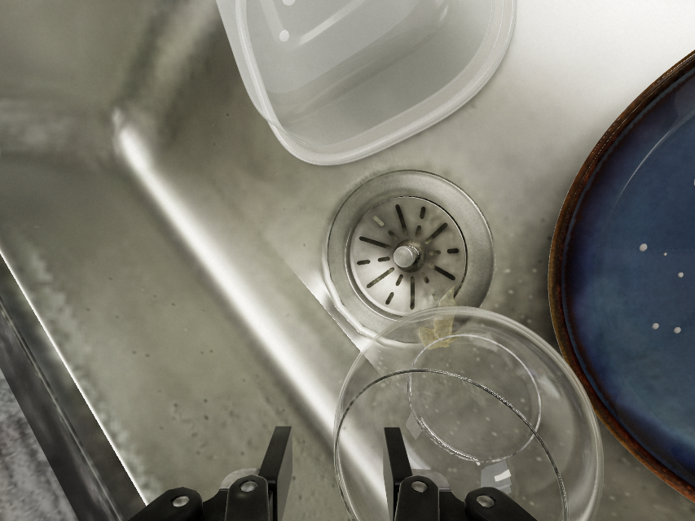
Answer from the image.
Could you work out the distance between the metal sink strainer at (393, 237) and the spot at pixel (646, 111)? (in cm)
15 centimeters
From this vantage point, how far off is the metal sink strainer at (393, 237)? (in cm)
27 centimeters
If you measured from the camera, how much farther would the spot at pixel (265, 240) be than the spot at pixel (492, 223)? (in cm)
7 centimeters
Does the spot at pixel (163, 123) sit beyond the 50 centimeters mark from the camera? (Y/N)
N
